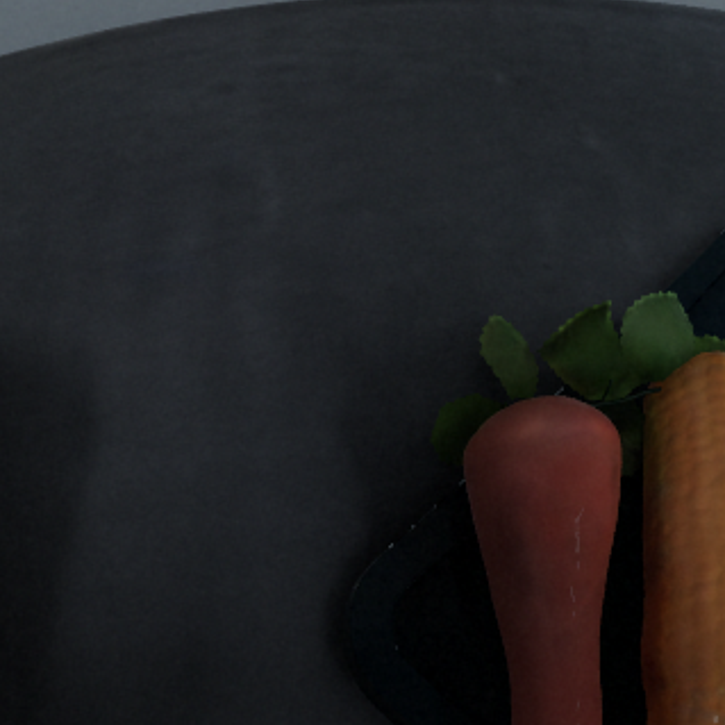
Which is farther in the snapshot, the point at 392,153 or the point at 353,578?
the point at 392,153

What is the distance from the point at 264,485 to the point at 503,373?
8.0 cm

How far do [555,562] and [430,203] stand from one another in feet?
0.590

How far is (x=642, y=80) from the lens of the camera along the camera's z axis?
363 mm

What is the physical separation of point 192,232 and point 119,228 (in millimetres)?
34

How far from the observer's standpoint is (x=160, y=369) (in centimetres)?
22.9

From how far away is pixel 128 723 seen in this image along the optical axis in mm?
157

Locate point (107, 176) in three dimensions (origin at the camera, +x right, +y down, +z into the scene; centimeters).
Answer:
(-12.2, -8.9, 29.8)

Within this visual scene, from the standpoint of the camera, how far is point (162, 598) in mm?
180

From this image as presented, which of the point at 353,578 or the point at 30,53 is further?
the point at 30,53

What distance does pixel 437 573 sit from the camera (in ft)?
0.588

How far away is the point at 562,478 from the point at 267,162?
21.2 cm

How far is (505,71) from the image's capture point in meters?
0.358

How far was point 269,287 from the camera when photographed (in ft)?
0.826

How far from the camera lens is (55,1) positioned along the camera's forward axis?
0.378m

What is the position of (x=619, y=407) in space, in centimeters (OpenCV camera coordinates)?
(7.3, 1.3, 18.2)

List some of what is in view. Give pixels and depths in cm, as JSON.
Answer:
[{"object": "red carrot", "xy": [562, 564], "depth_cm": 14.3}, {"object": "yellow-orange vegetable", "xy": [712, 576], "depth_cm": 13.4}]

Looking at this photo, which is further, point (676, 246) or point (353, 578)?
point (676, 246)
